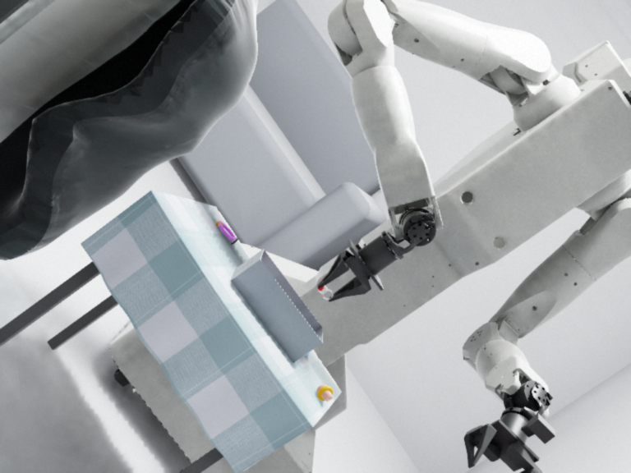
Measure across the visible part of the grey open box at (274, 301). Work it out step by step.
Physical size ≈ 19.7 cm
Edge pixels: (245, 262), (311, 350)
Apparent size = √((311 - 245)² + (350 - 262)²) = 110 px
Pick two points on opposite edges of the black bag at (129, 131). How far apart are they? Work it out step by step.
Physical size ≈ 16.8 cm
Edge pixels: (87, 75), (156, 166)
Apparent size = √((156 - 87)² + (166 - 75)²) = 114 px
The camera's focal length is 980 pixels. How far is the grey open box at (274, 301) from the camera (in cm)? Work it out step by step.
Distance = focal length × physical size / apparent size = 980 × 19.7 / 110 = 175.5 cm
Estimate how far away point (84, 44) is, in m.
1.33
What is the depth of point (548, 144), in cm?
205.4
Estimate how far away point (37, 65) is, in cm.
130.2
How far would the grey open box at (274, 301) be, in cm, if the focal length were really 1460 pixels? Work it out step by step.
Distance = focal length × physical size / apparent size = 1460 × 19.7 / 110 = 261.5 cm
